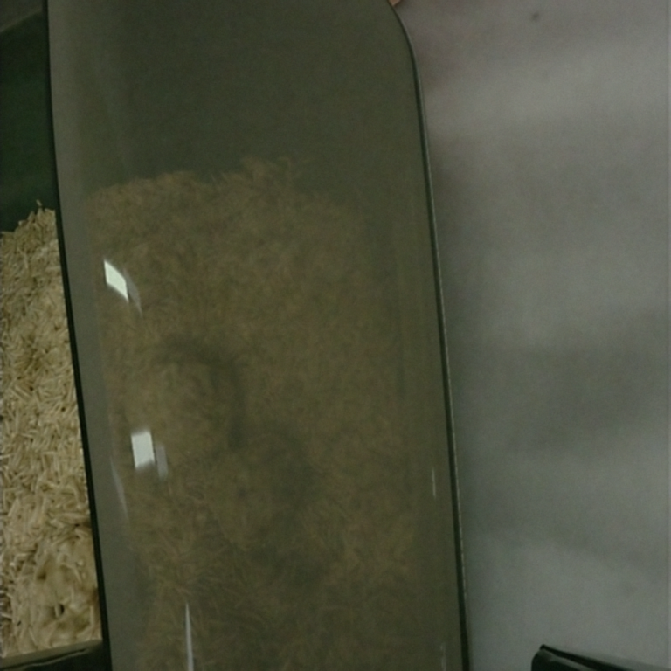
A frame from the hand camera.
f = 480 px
camera to the spot at pixel x=608, y=641 distance pls
Answer:
~4.5 inches
In this picture, how far from the camera is the spot at pixel x=626, y=149?
Answer:
~5.1 inches
What's the distance to the spot at pixel x=625, y=142 from the camera position?
Answer:
~5.2 inches
